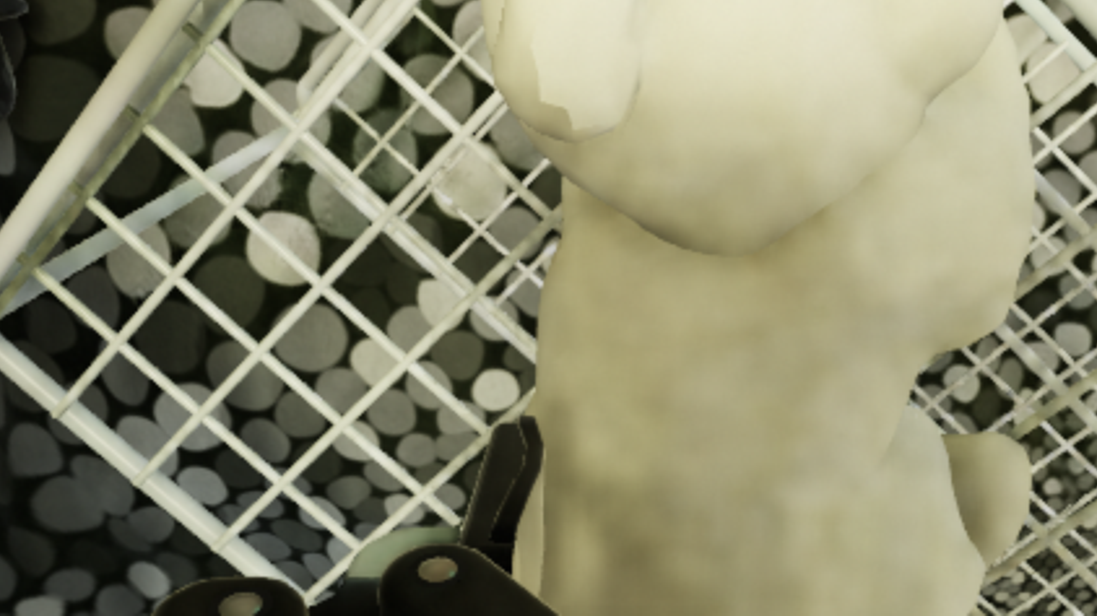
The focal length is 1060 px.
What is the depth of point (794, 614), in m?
0.172
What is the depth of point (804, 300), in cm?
16.0
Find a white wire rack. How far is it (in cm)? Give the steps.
Pixel: (165, 63)
Edges: (125, 50), (519, 325)
Size in pixels = sqrt((519 - 125)^2 + (325 - 50)^2) = 480 px
Physical size ≈ 10.2 cm
Distance = focal length * physical size / size in pixels = 1060 * 10.2 / 480 = 22.5 cm
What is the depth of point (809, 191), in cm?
15.6
